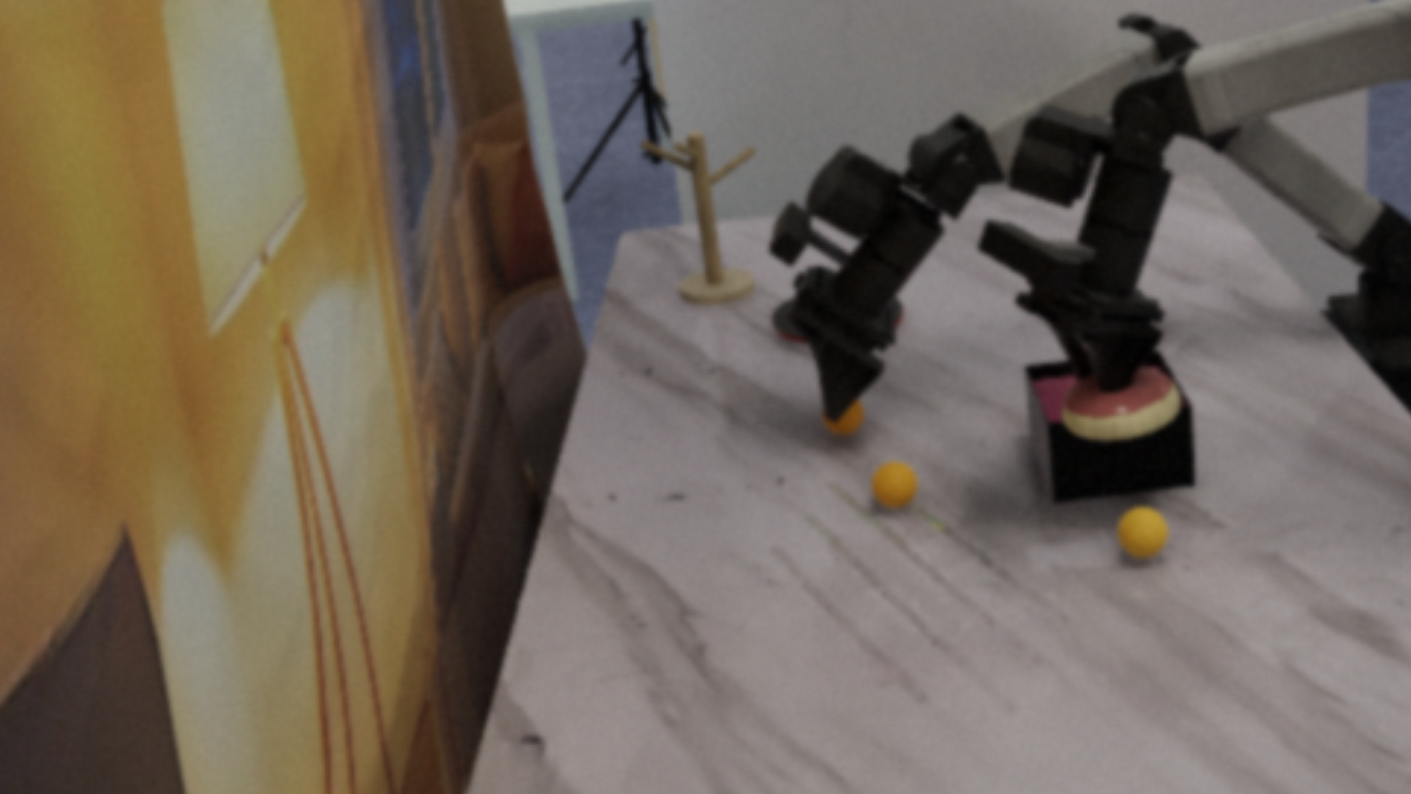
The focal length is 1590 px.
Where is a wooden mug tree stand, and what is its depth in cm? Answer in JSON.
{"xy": [712, 291], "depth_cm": 188.2}
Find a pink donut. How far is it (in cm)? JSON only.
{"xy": [1125, 414], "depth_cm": 126.6}
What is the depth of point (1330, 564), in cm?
124.7
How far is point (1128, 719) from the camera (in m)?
1.08
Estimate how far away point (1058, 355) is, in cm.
166.2
